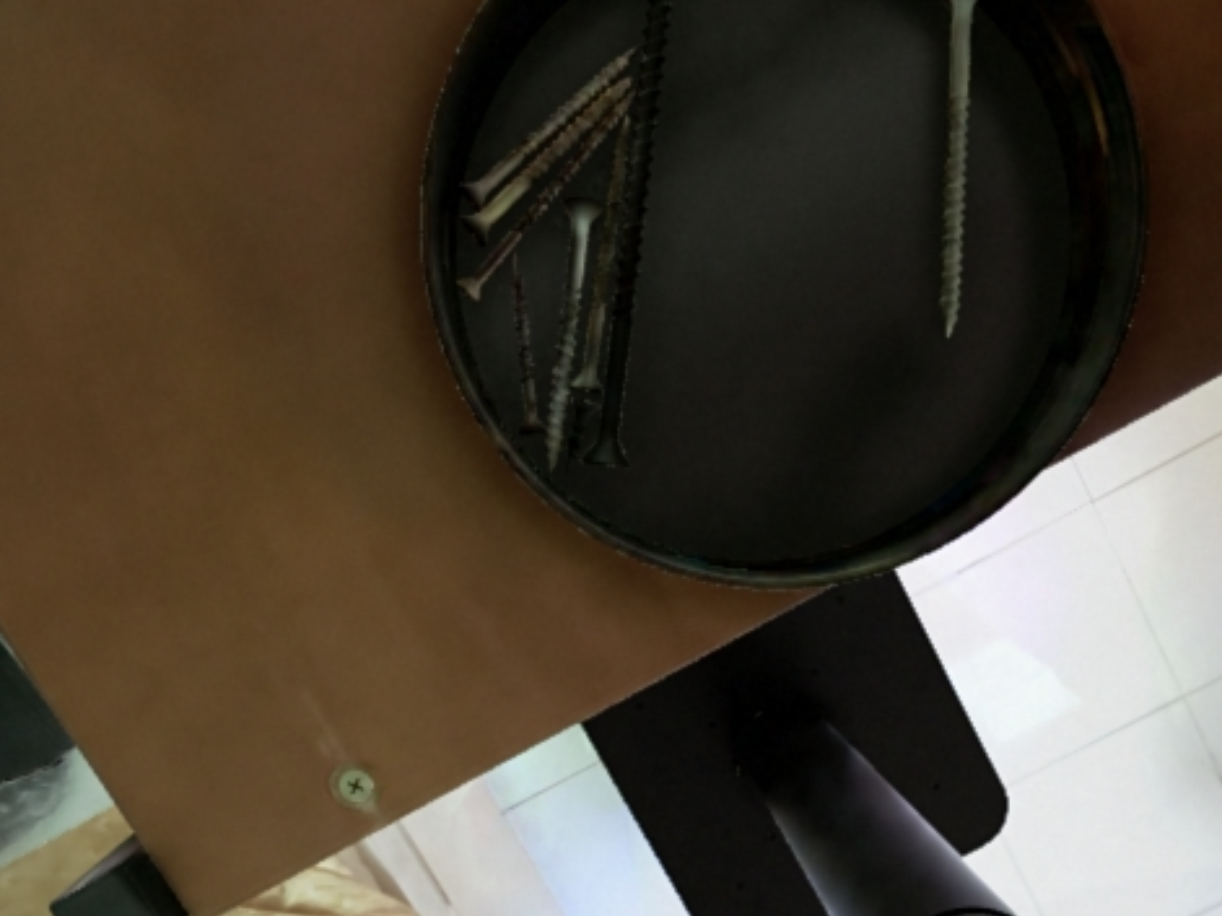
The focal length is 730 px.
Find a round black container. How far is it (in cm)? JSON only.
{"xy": [823, 424], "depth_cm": 14.1}
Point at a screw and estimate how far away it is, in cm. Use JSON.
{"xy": [478, 227], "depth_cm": 13.1}
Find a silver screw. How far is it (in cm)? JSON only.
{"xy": [582, 216], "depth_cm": 13.1}
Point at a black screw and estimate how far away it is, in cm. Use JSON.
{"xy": [655, 37], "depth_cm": 12.9}
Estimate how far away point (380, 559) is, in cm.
14.6
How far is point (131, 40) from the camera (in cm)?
13.5
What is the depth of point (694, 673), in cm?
118.7
